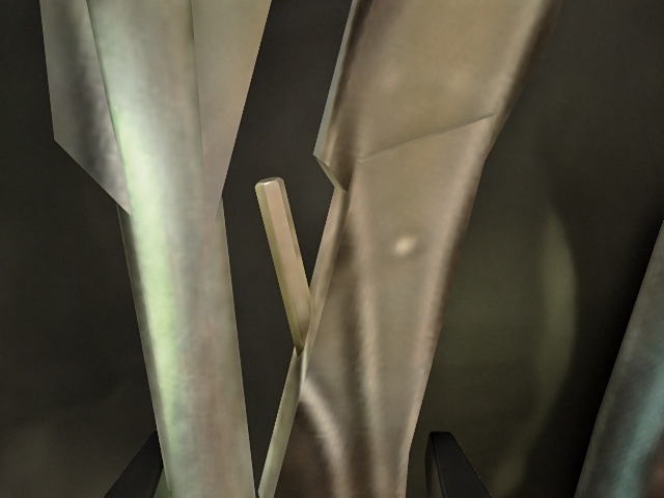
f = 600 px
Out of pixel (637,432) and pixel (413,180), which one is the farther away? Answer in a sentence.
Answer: Pixel (637,432) is more distant.
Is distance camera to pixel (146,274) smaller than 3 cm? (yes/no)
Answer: No
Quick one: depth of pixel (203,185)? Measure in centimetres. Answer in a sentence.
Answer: Pixel (203,185) sits about 8.2 cm away.
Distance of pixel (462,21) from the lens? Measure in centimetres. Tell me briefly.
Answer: 8.3 cm from the camera.
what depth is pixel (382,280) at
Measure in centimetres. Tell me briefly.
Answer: About 9.1 cm.
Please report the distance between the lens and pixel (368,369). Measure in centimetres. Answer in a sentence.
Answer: It's 9.6 cm away.
